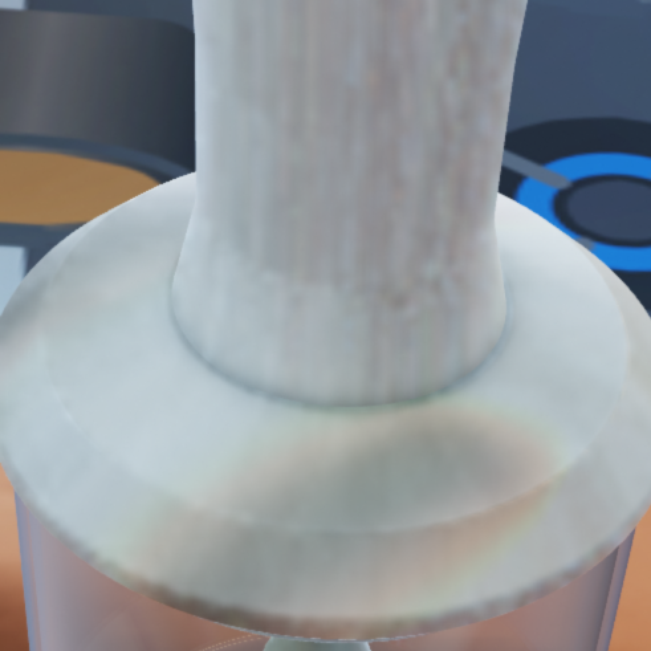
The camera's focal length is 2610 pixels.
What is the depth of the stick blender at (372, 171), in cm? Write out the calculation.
Real span ≈ 4.4 cm
Edge pixels: (196, 163), (499, 178)
Span in pixels = √((499 − 196)² + (178 − 163)²) = 303 px
Depth = focal length × real span / span in pixels = 2610 × 4.4 / 303 = 37.9 cm
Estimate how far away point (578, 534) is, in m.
0.390
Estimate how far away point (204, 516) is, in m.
0.377
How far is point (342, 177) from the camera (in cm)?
36.2
